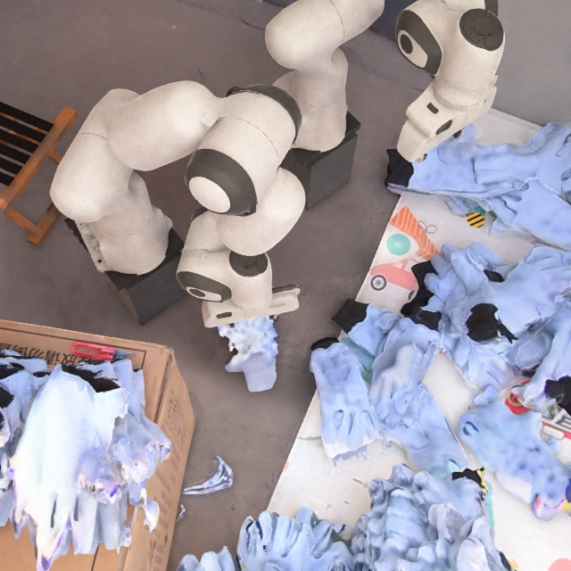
How far is the small wooden stool located at (49,134) located from the light blue glove located at (466,362)? In feet, please.
Answer:
Approximately 3.5 ft.
The small wooden stool located at (49,134) — depth? In feet, please.
Answer:
Approximately 5.6 ft.
Find the depth of the point at (183,118). In feet, please.
Answer:
Approximately 3.5 ft.
Judge whether the light blue glove located at (466,362) lies more than 4 ft away from the camera. Answer yes or no.
Answer:
Yes.
Report the depth value at the point at (352,501). In feet, please.
Answer:
Approximately 5.2 ft.
Guess how far the point at (305,542) is from the lens. In feet, please.
Answer:
Approximately 4.6 ft.
By how much does the camera's distance to the point at (230,271) exceed its distance to the point at (21,444)? In feet, please.
Answer:
Approximately 1.3 ft.
